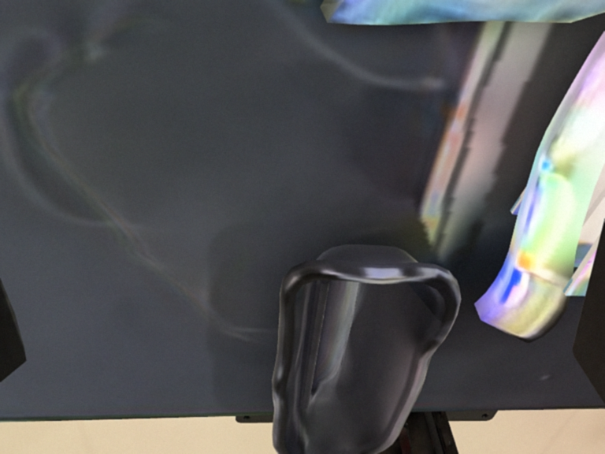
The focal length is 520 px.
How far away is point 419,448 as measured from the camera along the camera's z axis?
2.503 ft

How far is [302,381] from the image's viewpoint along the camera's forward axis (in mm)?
211

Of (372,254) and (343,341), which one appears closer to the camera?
(372,254)

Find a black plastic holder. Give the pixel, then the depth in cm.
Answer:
[325,400], 22.4 cm

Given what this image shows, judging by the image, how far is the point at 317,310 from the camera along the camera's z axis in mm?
172

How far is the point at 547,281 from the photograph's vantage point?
15.7 cm

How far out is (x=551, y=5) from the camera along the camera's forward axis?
10.4 cm

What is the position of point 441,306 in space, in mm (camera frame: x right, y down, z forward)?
(41, 24, 156)

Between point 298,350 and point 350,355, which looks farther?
point 350,355

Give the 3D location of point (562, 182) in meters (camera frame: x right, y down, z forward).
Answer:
(0.068, -0.012, 0.138)

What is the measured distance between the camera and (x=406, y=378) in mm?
188

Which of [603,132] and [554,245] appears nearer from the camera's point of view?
[603,132]

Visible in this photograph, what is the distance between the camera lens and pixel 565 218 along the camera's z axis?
0.144 meters

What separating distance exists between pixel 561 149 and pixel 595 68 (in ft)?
0.069

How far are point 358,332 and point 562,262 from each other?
0.261 feet

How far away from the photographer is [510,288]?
0.163 metres

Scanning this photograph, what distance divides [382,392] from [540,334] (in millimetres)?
69

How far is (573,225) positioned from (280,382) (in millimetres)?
102
